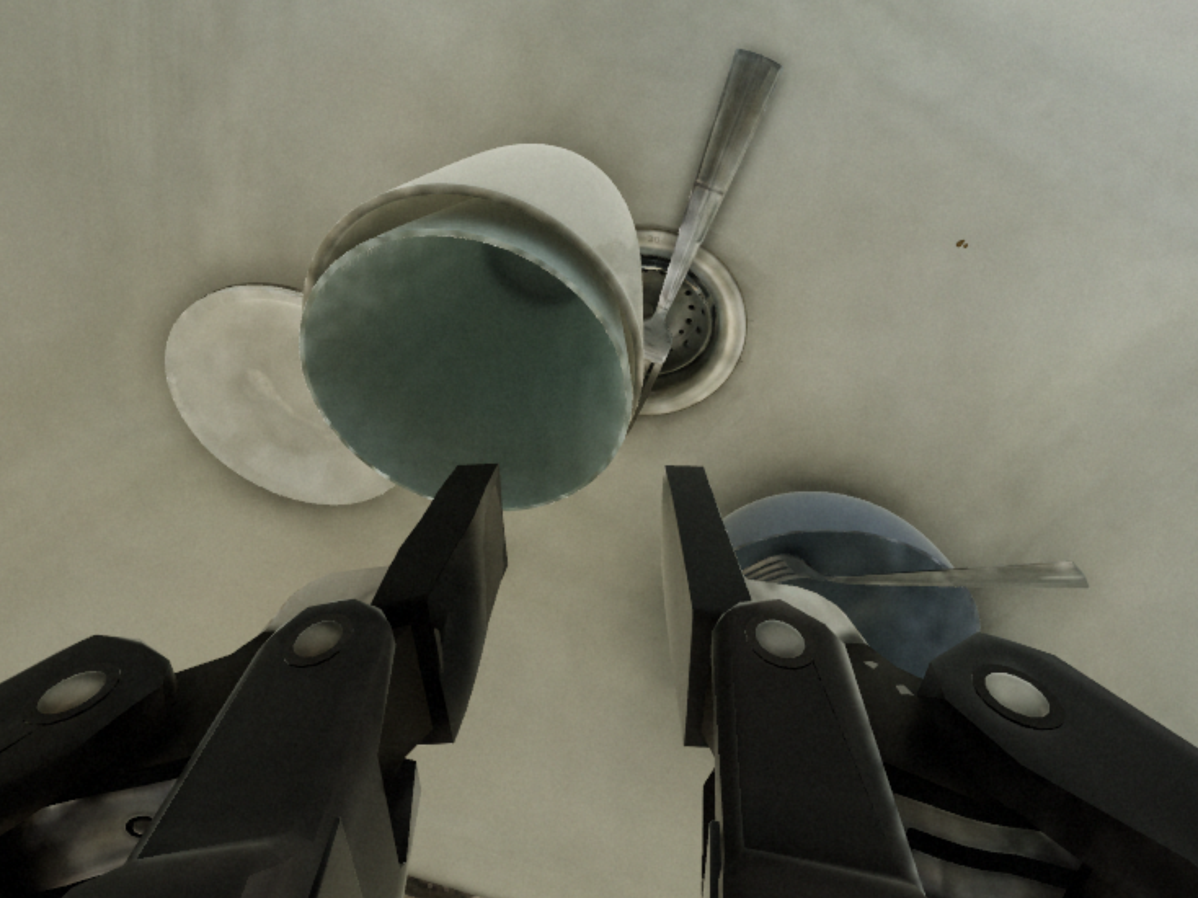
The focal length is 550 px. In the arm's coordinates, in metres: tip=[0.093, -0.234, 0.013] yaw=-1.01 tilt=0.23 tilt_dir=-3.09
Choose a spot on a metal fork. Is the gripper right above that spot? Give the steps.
Metal fork: at (723, 142)
Spot straight below the gripper: (622, 347)
Error right in the picture ≈ 0.031 m
Error up in the picture ≈ 0.041 m
Picture right, in the arm's axes = (cos(yaw), sin(yaw)) = (cos(-1.01), sin(-1.01)) = (0.532, -0.847)
Picture up, in the arm's axes = (-sin(yaw), cos(yaw)) = (0.847, 0.532)
Move = error right * picture right + error up * picture up = 0.031 * (0.532, -0.847) + 0.041 * (0.847, 0.532) = (0.051, -0.004) m
Goal = tip + move = (0.093, -0.234) + (0.051, -0.004) = (0.144, -0.238) m
Distance to move = sqrt(0.051^2 + (-0.004)^2) = 0.051 m
Lined up (within 0.02 m)? 0.051 >= 0.02, so no
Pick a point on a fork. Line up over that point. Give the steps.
Fork: at (802, 570)
Spot straight below the gripper: (622, 347)
Error right in the picture ≈ 0.107 m
Error up in the picture ≈ -0.207 m
Picture right, in the arm's axes = (cos(yaw), sin(yaw)) = (cos(-1.01), sin(-1.01)) = (0.532, -0.847)
Picture up, in the arm's axes = (-sin(yaw), cos(yaw)) = (0.847, 0.532)
Move = error right * picture right + error up * picture up = 0.107 * (0.532, -0.847) + (-0.207) * (0.847, 0.532) = (-0.118, -0.201) m
Goal = tip + move = (0.093, -0.234) + (-0.118, -0.201) = (-0.025, -0.435) m
Distance to move = sqrt((-0.118)^2 + (-0.201)^2) = 0.233 m
Already lined up (within 0.02 m)? 0.233 >= 0.02, so no
